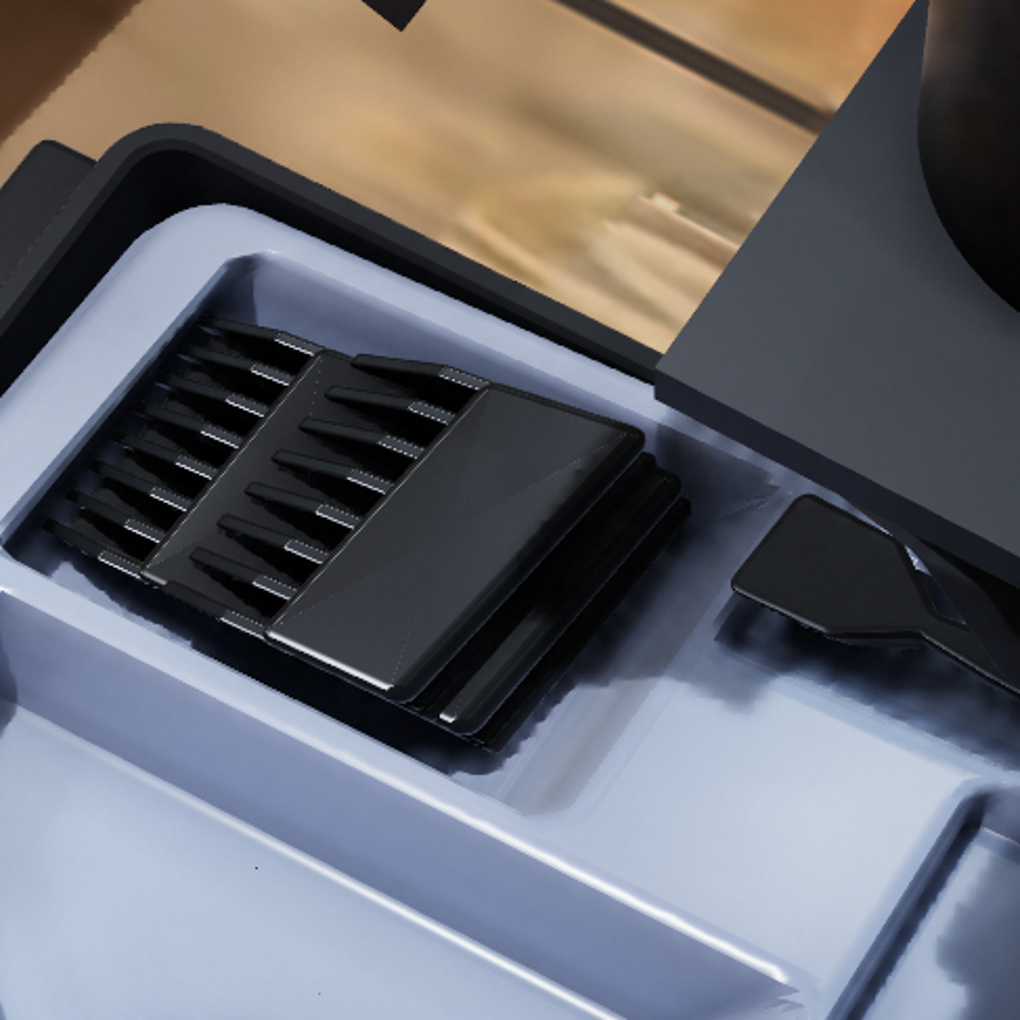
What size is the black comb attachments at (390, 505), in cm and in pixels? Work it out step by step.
Physical span: about 7.5 cm
Edge pixels: (165, 397), (613, 613)
Apparent span = sqrt((613 - 165)^2 + (613 - 397)^2) = 497 px
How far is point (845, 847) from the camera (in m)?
0.477
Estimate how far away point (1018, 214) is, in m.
0.340
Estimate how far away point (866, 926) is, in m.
0.470
